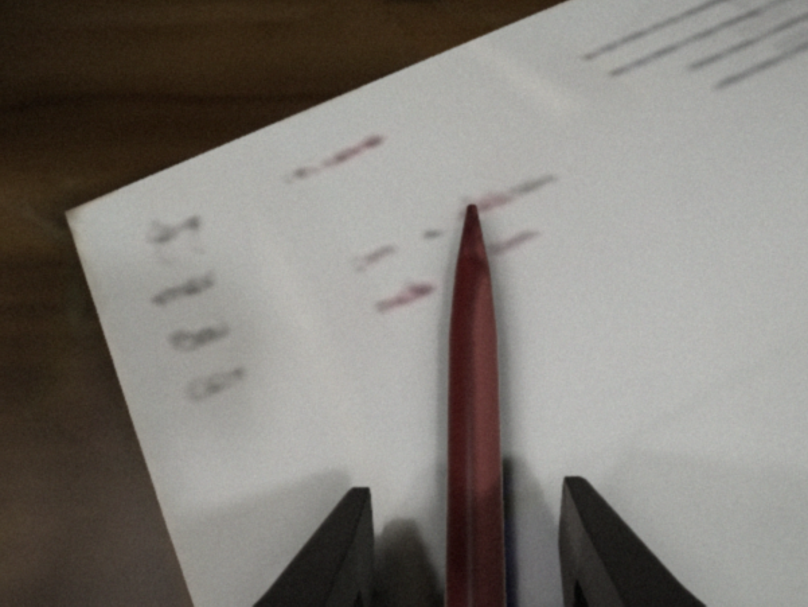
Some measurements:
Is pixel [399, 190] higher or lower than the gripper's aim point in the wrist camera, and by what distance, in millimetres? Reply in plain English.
I'd say 30 mm up.
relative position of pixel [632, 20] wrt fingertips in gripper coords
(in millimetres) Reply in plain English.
41 mm to the right, 60 mm up and 105 mm forward to reach pixel [632, 20].
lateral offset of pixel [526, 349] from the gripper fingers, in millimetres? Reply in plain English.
I'd say 12 mm to the right.
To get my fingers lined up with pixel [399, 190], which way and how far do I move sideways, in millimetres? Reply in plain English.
Around 14 mm to the left.
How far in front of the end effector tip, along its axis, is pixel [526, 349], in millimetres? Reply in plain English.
32 mm forward.
